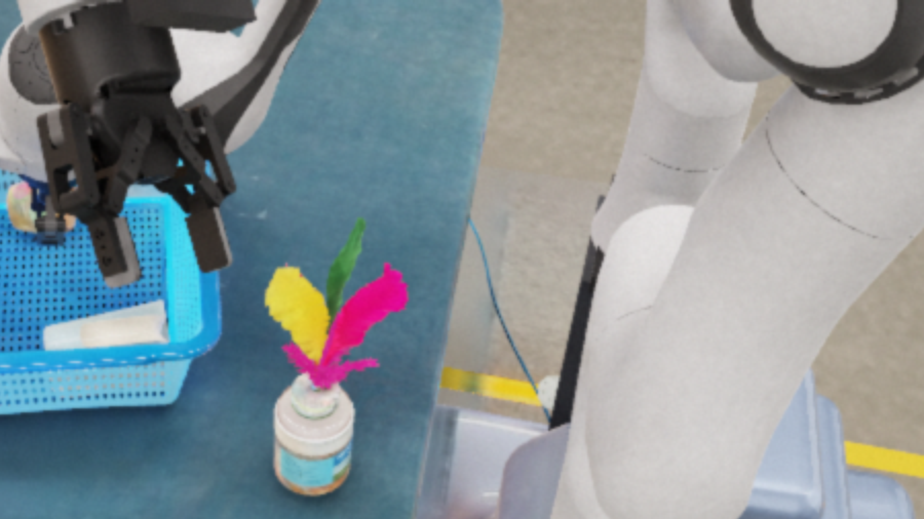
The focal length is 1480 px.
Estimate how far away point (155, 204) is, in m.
1.525
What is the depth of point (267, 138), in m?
1.630
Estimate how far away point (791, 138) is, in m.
0.811
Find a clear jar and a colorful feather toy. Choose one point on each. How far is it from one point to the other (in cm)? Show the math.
Clear jar: pixel (304, 472), depth ≈ 126.9 cm
Colorful feather toy: pixel (323, 392), depth ≈ 124.3 cm
Offset in the image plane ≈ 7.3 cm
Depth offset = 126.9 - 124.3 = 2.6 cm
Total distance = √(offset in the image plane² + depth offset²) = √(7.3² + 2.6²) = 7.7 cm
